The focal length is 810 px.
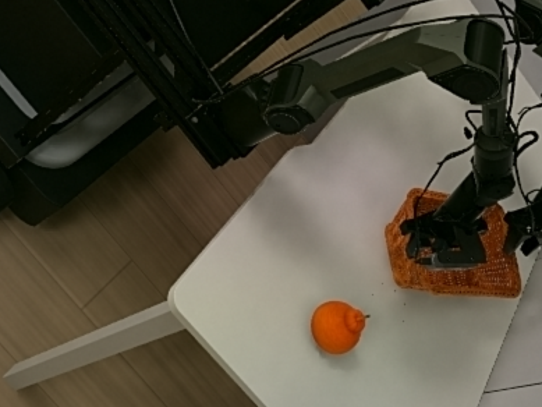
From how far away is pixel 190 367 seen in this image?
2.048 meters

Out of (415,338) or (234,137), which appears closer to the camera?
(234,137)

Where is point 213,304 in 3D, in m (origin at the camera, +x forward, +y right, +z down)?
(1.224, -0.084, 0.150)

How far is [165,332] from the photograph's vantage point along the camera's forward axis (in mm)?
1324

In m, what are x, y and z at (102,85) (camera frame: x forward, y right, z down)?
(1.832, -0.374, -0.263)

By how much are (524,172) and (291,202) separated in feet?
2.492

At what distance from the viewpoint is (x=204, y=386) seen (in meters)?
2.056

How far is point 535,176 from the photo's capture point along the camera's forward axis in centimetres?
191.5

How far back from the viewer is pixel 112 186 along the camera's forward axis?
2068mm

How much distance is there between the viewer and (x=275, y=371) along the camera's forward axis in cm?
125.6

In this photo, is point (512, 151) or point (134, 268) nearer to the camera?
point (512, 151)

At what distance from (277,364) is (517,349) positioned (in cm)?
57.8

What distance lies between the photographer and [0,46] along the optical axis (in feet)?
5.392

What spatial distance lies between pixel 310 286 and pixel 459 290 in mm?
287

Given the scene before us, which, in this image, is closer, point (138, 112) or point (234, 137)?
point (234, 137)

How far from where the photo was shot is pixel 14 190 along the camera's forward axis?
1.771m

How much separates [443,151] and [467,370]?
462mm
